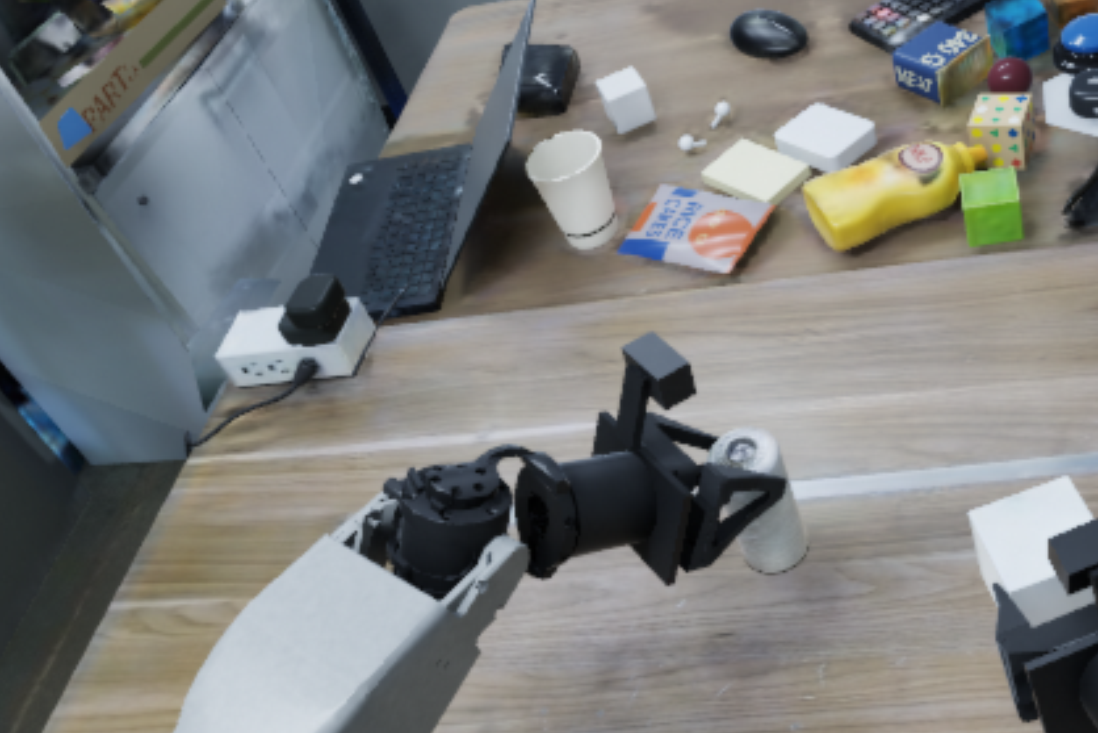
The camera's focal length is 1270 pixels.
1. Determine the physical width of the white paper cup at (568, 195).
0.07 m
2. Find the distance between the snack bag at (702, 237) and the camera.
1.34 m
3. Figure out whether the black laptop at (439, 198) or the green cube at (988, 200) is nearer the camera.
the green cube
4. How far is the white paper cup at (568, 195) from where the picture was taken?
1.35 m
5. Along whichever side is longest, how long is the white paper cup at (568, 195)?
0.13 m
